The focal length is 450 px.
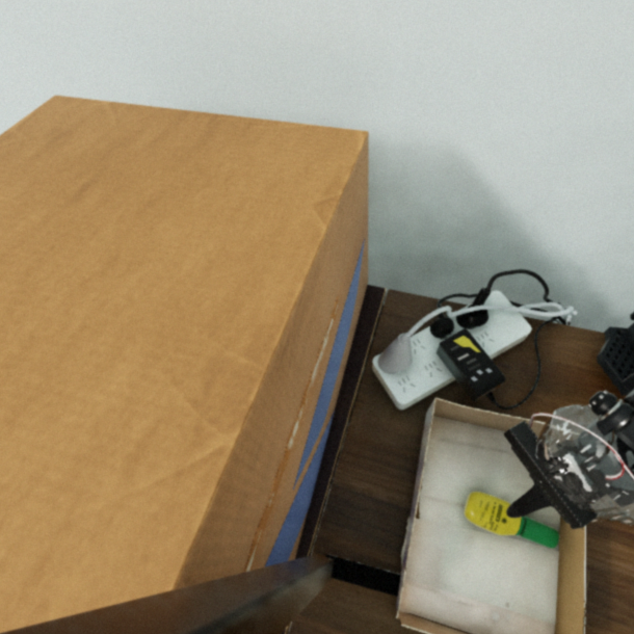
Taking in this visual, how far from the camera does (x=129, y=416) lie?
9.87 inches

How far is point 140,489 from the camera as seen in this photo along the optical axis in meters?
0.23

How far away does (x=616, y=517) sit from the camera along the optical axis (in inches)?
13.85

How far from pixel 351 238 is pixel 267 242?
0.482ft

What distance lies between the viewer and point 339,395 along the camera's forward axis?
611 mm

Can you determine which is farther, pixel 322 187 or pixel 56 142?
pixel 56 142

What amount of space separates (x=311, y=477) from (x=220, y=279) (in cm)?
30.0

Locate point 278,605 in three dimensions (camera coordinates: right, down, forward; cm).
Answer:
(-1.7, 12.4, 19.2)

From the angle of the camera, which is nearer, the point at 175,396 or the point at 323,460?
the point at 175,396

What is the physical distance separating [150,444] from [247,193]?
222 mm

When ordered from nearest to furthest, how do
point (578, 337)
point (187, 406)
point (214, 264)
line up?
point (187, 406)
point (214, 264)
point (578, 337)

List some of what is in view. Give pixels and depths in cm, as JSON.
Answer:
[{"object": "adapter", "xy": [478, 367], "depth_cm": 54.8}, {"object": "white plug", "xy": [395, 354], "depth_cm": 56.8}, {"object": "yellow bottle", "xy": [481, 505], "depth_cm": 50.2}]

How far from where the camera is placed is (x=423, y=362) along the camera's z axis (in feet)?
1.94

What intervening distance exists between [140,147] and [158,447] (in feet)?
1.03

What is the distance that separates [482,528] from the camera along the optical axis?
51.5 centimetres

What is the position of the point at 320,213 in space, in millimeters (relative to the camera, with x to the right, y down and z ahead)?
(3, -82, 358)

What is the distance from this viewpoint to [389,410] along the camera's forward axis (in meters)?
0.59

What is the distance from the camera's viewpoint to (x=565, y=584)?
1.536 ft
